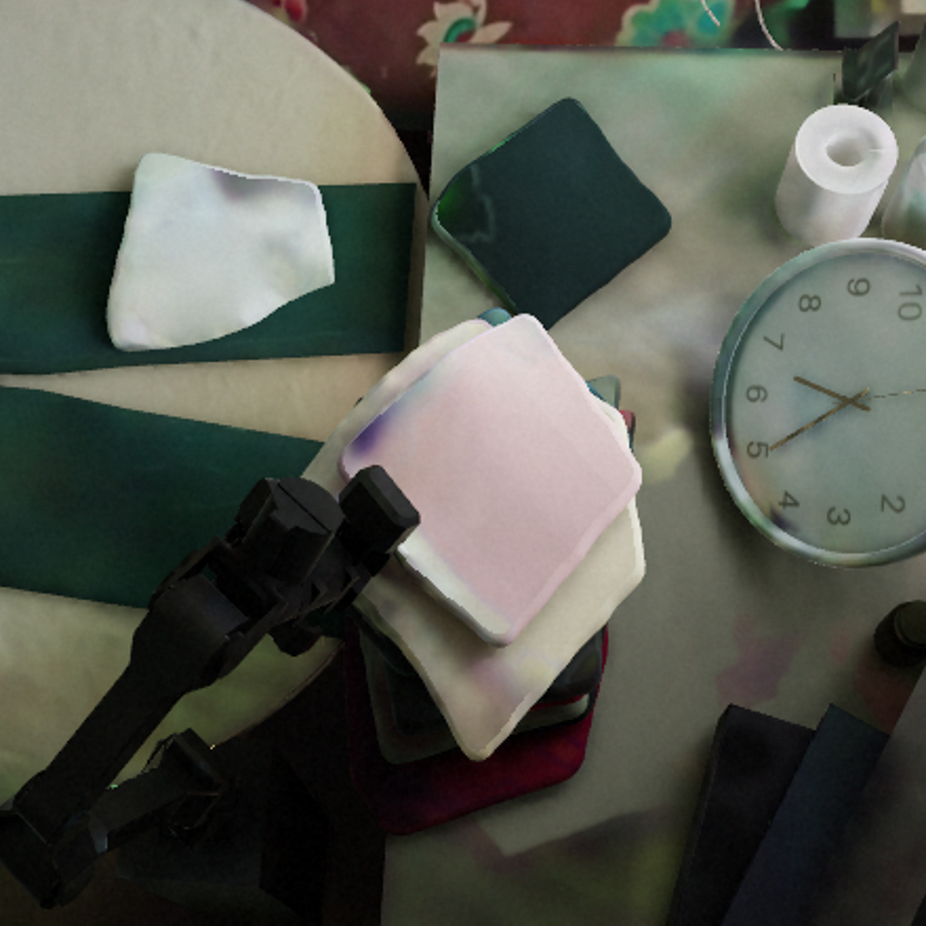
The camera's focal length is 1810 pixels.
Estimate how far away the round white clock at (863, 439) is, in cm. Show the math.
Real size ≈ 30.7 cm
Edges: (863, 238), (863, 567)
Size in pixels = 567 − 238 = 329 px
Depth = focal length × real size / size in pixels = 1810 × 30.7 / 329 = 168.9 cm
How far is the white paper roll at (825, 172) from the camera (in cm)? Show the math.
Real size ≈ 9.8 cm
Edges: (787, 158), (881, 193)
Size in pixels = √((881 − 787)² + (193 − 158)²) = 100 px
Depth = focal length × real size / size in pixels = 1810 × 9.8 / 100 = 177.4 cm
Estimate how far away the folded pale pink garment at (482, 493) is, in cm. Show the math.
Real size ≈ 22.3 cm
Edges: (399, 565), (593, 399)
Size in pixels = √((593 − 399)² + (565 − 399)²) = 255 px
Depth = focal length × real size / size in pixels = 1810 × 22.3 / 255 = 158.3 cm
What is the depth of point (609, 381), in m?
1.74
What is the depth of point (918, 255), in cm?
166.4
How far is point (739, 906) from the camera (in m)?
1.56
